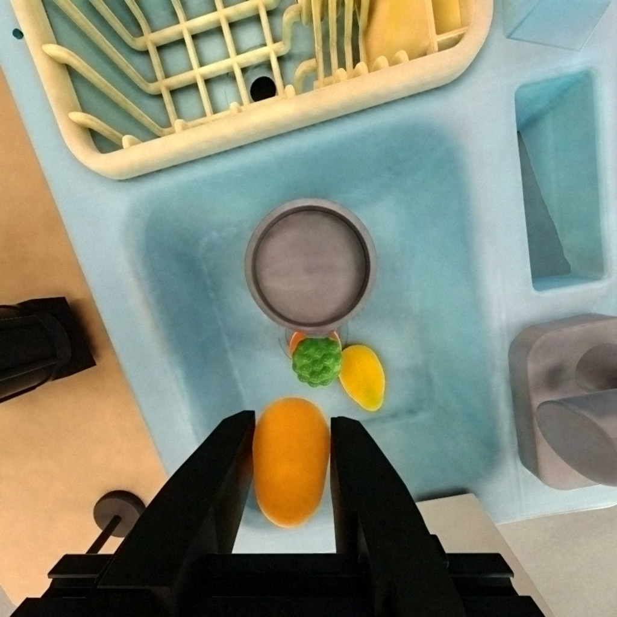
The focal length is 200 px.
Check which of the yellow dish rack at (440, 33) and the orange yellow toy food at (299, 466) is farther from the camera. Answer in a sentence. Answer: Between the orange yellow toy food at (299, 466) and the yellow dish rack at (440, 33), the one that lies farther from the camera is the yellow dish rack.
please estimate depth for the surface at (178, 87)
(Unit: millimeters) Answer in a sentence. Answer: From where the picture was taken, the surface at (178, 87) is about 134 millimeters away.
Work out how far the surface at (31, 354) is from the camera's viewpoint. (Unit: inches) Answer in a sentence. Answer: The surface at (31, 354) is at a depth of 7.4 inches.
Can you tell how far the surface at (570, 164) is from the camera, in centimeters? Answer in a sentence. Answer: From where the picture was taken, the surface at (570, 164) is about 10.1 centimeters away.
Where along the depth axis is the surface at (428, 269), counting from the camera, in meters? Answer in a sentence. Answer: The z-distance from the camera to the surface at (428, 269) is 0.134 meters.
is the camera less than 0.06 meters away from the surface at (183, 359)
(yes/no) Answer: No.
